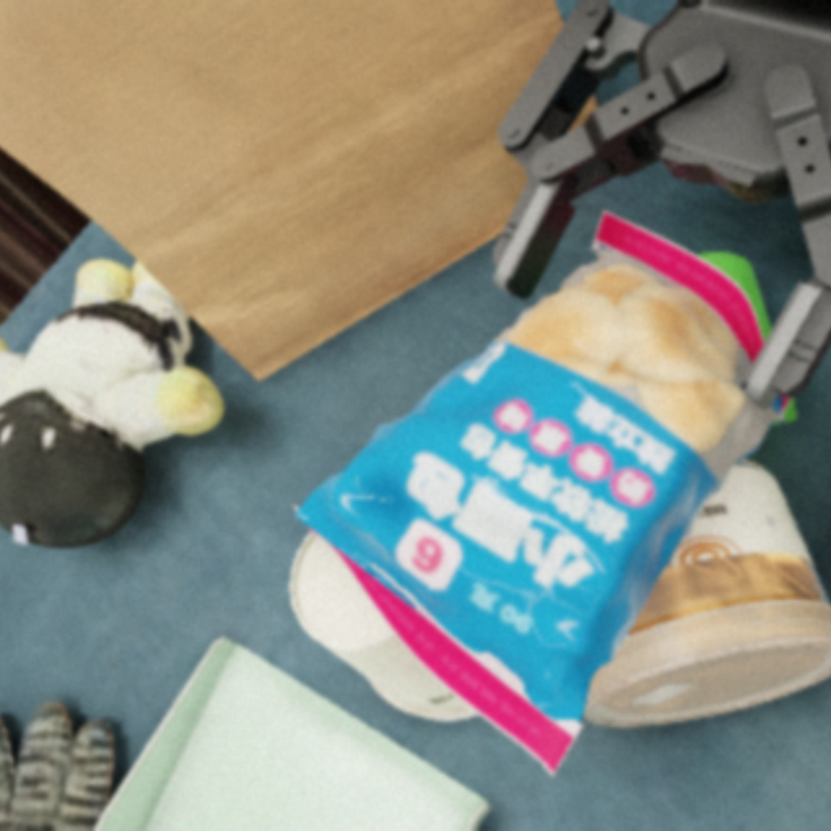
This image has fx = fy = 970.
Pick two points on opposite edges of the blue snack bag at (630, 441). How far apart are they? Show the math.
Real span ≈ 16.5 cm
Edges: (410, 653), (758, 320)
Apparent span = sqrt((758 - 410)^2 + (653 - 320)^2) = 482 px
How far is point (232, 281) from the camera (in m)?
0.445
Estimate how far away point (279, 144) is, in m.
0.391
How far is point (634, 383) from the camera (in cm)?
27.5
